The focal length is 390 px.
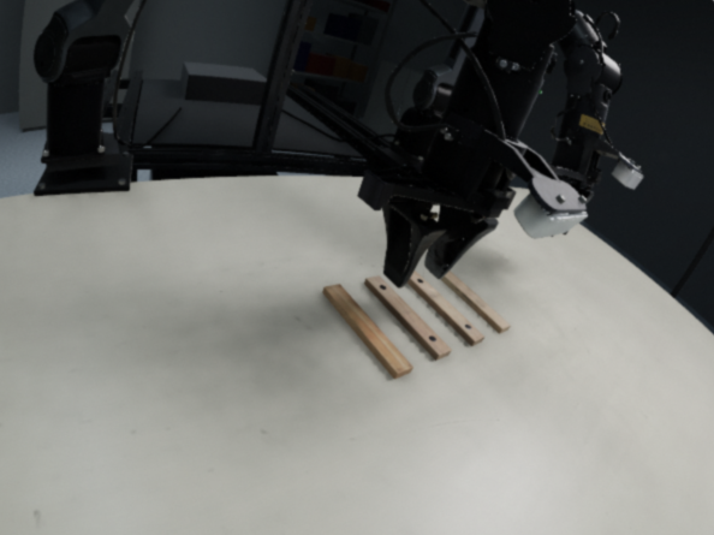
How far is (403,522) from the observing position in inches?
7.71

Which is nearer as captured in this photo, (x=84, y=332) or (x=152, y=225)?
(x=84, y=332)

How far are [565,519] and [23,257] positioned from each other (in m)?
0.498

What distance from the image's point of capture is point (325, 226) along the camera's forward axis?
46.7 cm

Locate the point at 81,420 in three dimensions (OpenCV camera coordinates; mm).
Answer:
(-168, 89, 184)

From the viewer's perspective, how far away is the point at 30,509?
128mm

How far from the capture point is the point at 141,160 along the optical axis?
1.938 ft

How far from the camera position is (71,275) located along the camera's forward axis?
0.276 m

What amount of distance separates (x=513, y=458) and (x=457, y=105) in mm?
257

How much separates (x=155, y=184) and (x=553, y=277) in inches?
22.66

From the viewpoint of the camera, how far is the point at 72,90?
0.317 meters

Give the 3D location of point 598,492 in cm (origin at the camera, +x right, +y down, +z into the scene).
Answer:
(19.5, 17.9, 23.9)

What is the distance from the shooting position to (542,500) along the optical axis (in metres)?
0.226

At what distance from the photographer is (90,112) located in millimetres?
349

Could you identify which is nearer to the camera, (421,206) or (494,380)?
(421,206)

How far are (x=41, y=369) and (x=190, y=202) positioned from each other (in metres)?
0.270

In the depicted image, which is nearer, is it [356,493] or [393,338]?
[356,493]
